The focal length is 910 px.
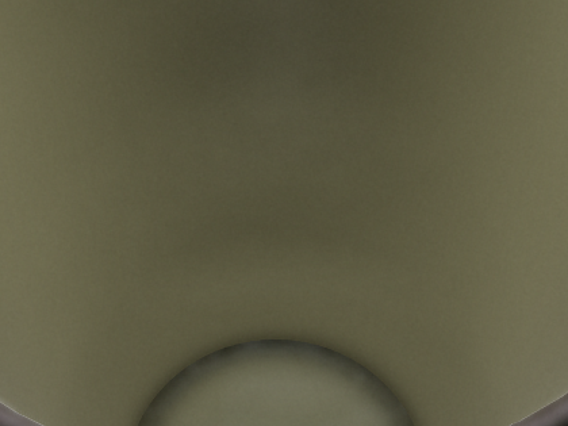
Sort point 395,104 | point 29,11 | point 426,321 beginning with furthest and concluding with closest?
point 426,321
point 395,104
point 29,11

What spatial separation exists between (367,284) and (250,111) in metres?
0.041

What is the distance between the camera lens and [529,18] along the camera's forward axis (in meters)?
0.110

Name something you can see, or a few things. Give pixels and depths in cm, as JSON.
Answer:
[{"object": "cream cup", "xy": [217, 219], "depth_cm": 15.3}]

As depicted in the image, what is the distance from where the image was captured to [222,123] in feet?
0.456

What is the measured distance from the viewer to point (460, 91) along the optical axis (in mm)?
123

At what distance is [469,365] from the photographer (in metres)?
0.143

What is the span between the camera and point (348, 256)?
158 mm

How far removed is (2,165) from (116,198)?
0.087 ft

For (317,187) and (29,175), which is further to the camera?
(317,187)

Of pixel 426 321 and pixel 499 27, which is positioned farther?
pixel 426 321

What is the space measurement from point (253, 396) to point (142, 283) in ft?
0.122

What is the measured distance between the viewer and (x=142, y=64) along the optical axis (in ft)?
0.413

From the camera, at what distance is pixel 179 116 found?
0.444 ft

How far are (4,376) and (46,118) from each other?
34mm

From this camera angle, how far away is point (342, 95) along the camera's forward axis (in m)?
0.135

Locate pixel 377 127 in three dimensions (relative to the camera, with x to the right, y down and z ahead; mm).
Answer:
(14, -13, 136)

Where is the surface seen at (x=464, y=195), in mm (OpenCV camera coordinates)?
(26, -2, 132)
